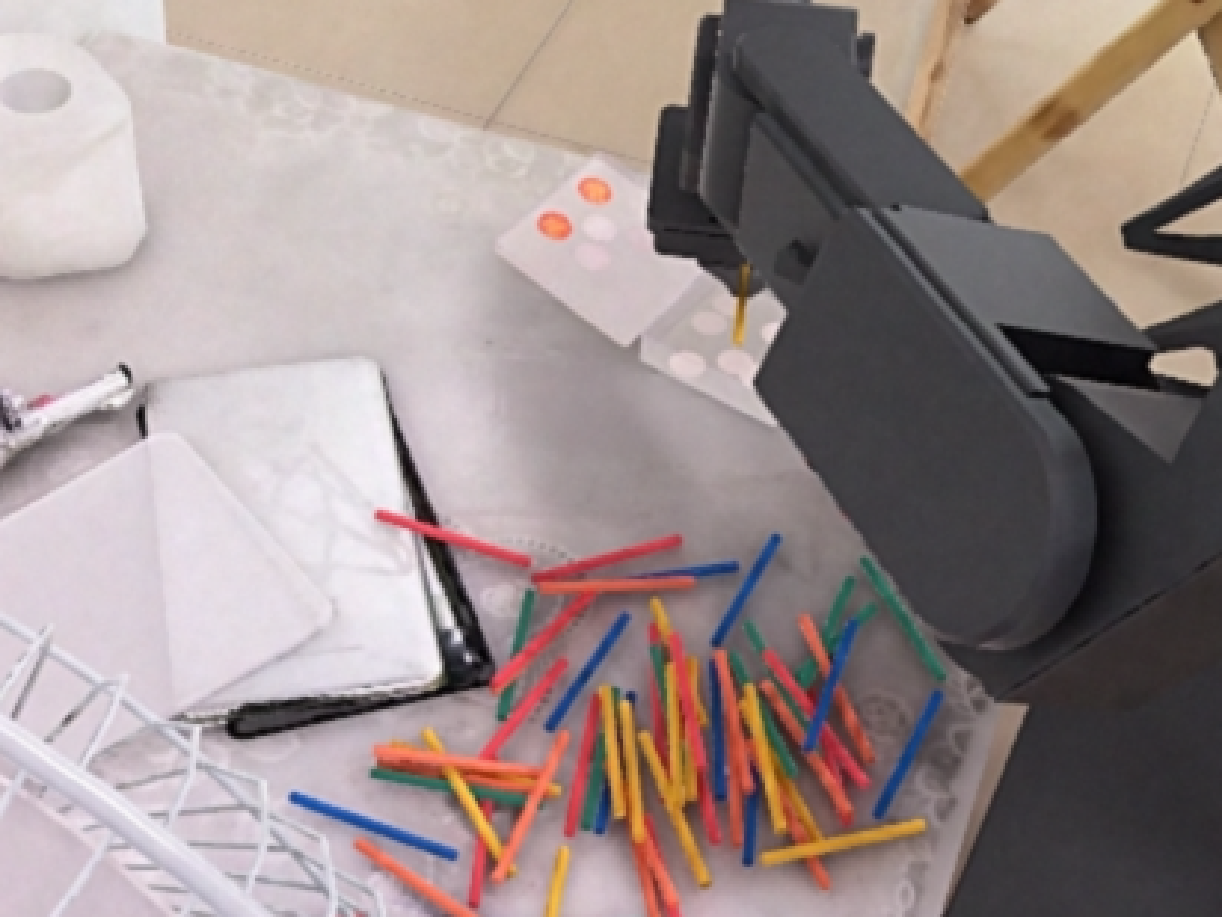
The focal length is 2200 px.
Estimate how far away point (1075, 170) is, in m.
2.002
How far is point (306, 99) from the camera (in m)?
1.262
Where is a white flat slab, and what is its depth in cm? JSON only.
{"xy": [271, 446], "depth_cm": 104.7}
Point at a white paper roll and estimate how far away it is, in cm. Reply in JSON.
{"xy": [37, 120], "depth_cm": 109.4}
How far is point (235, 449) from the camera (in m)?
1.045
